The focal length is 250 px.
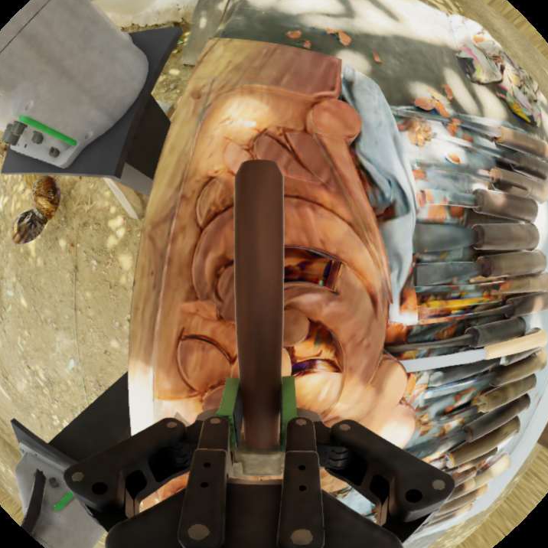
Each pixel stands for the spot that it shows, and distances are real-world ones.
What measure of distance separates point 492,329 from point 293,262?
0.771ft

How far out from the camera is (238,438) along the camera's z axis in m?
0.102

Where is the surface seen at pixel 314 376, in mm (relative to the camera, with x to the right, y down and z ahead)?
(31, 79, 177)

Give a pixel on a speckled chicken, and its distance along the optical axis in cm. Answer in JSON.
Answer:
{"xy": [25, 221], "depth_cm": 74.8}

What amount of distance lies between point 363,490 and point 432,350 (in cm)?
19.5

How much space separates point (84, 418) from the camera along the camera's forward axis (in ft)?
1.154

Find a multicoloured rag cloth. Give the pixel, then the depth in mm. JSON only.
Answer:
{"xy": [474, 78], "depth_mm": 181}

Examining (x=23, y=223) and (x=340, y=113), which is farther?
(x=23, y=223)

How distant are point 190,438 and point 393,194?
0.202 meters

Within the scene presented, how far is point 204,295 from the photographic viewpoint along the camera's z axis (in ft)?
0.550

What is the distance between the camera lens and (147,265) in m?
0.163

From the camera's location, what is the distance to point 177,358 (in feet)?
0.562

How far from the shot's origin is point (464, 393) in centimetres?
22.5

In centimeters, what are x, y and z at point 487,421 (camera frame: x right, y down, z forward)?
(30.1, 20.8, 20.9)

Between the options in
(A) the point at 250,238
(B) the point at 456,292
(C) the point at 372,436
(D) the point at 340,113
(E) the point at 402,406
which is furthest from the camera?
(B) the point at 456,292

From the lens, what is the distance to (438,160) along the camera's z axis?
0.200 meters

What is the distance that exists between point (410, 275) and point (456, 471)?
0.354 meters

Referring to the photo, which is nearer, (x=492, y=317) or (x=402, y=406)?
(x=402, y=406)

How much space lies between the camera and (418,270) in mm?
196

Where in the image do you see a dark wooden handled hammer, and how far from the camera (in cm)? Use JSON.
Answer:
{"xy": [252, 317], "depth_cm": 11.7}
